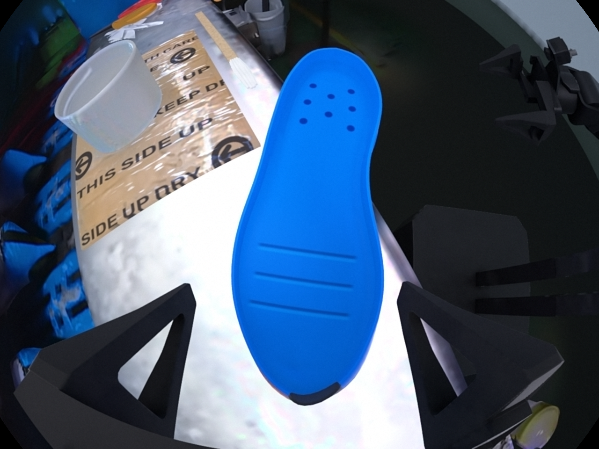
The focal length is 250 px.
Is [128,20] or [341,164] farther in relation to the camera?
[128,20]

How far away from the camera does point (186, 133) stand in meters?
0.176

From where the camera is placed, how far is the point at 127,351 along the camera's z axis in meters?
0.054

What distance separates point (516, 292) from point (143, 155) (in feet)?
3.764

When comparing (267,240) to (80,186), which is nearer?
(267,240)

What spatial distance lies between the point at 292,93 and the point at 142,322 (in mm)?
165

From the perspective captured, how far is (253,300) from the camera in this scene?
0.445 feet

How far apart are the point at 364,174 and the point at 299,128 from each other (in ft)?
0.176

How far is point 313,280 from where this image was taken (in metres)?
0.139

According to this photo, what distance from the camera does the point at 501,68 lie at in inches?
9.28

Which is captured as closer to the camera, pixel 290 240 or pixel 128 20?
pixel 290 240

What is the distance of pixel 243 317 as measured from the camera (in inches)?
5.06

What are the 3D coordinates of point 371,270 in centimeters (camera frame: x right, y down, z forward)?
(4.2, 2.7, 13.8)

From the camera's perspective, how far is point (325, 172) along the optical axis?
149 mm

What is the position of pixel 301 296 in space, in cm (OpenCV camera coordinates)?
(0.1, 4.1, 13.7)

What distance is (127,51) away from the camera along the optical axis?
0.488ft

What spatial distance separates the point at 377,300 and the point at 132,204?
18.7cm
